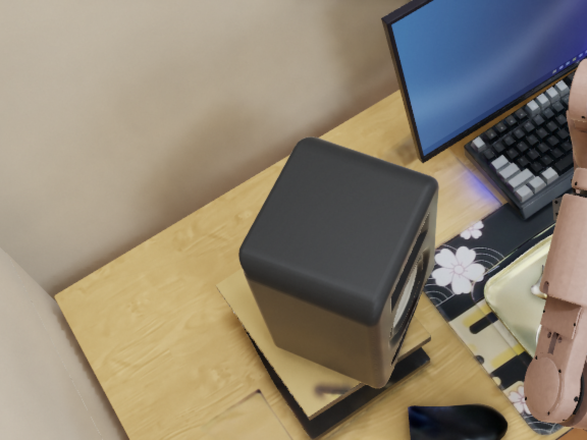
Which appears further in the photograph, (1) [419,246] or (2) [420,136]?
(2) [420,136]

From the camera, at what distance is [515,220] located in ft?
4.059

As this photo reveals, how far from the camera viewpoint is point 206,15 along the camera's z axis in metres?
1.057

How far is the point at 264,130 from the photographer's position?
4.334 ft

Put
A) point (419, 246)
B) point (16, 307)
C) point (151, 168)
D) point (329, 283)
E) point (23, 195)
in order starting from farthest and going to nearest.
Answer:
point (151, 168) > point (23, 195) > point (16, 307) > point (419, 246) > point (329, 283)

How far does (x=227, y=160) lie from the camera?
1.328 m

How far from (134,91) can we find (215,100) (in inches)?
5.56

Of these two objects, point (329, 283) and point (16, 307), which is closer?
point (329, 283)

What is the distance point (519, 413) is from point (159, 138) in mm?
614

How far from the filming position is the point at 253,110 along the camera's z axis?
1.264m

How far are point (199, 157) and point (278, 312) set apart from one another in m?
0.433

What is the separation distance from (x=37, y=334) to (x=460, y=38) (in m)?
0.644

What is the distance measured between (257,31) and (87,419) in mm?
542

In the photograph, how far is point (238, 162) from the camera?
1349 millimetres

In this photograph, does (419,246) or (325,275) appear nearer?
(325,275)

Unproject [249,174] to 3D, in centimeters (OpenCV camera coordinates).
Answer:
(-7.2, -7.4, 139.4)

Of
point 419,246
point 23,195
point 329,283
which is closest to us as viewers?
point 329,283

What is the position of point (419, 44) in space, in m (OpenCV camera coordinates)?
(0.152, -0.212, 1.023)

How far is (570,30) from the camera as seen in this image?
119.2cm

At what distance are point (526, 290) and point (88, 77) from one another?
0.652 metres

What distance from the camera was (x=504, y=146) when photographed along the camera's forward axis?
4.131 ft

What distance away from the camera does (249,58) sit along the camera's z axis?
1166mm

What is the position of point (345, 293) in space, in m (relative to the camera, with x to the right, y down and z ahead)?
(0.050, 0.071, 0.815)
